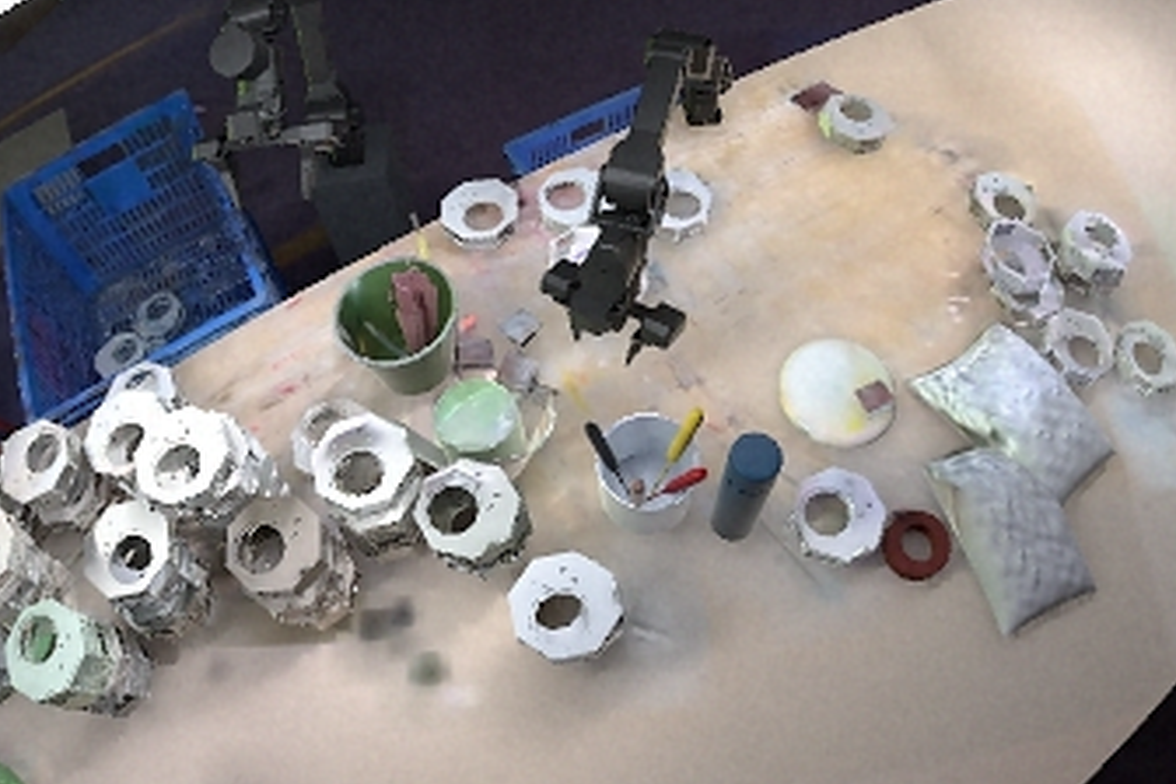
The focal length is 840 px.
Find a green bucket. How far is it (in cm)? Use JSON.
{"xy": [383, 365], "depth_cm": 102.6}
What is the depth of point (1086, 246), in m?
1.107
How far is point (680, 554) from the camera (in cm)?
102.5
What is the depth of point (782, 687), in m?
0.938
